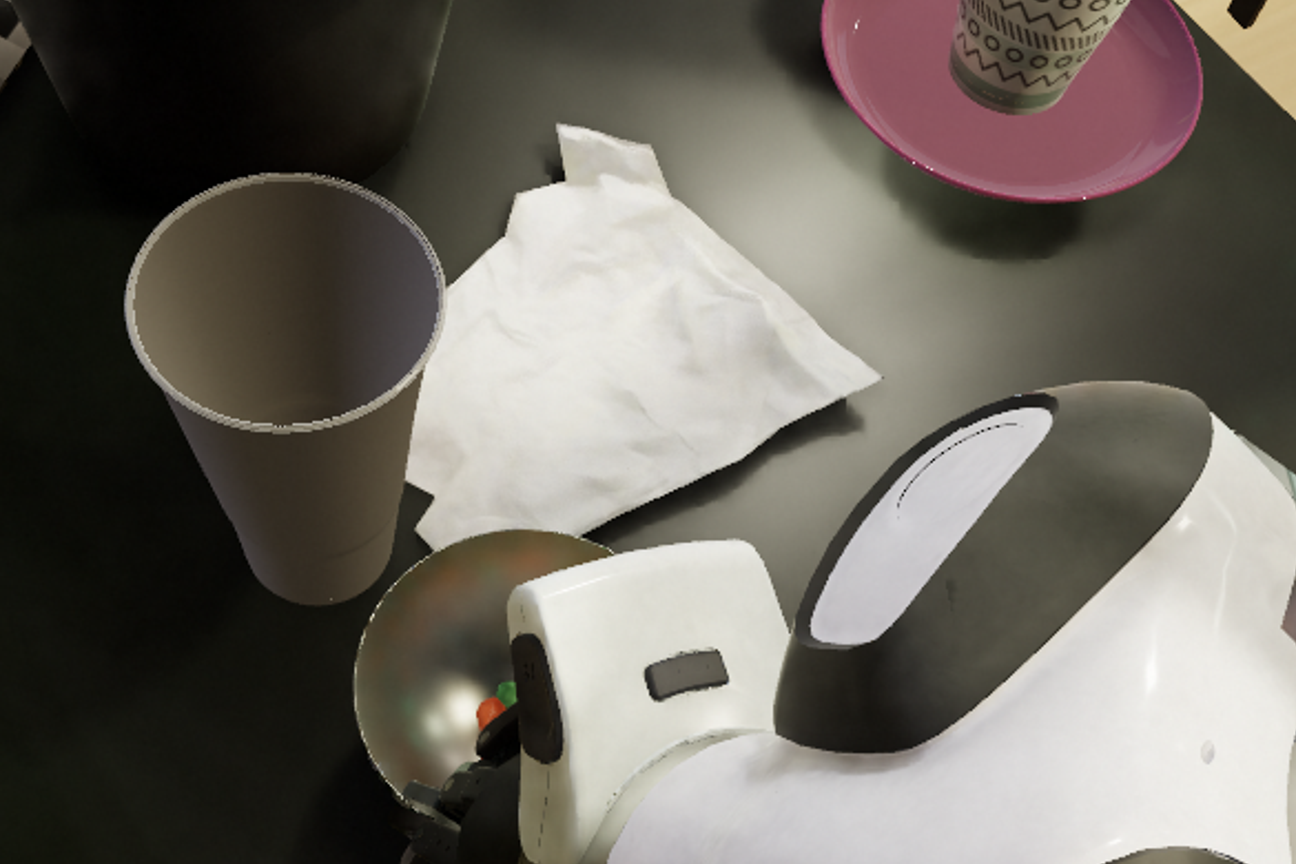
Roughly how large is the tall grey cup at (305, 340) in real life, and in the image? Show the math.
Physical span ≈ 13.5 cm
Endpoints: (221, 184), (398, 513)
Span in the image = √((398 - 221)² + (513 - 184)²) = 374 px
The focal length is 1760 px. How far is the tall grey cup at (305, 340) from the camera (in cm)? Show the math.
Depth = focal length · physical span / span in the image = 1760 · 13.5 / 374 = 63.5 cm
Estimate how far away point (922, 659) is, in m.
0.334
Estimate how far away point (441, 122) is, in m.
0.816
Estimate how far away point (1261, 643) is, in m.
0.334
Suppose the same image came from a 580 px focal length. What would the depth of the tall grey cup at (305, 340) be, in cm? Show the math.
Depth = focal length · physical span / span in the image = 580 · 13.5 / 374 = 20.9 cm
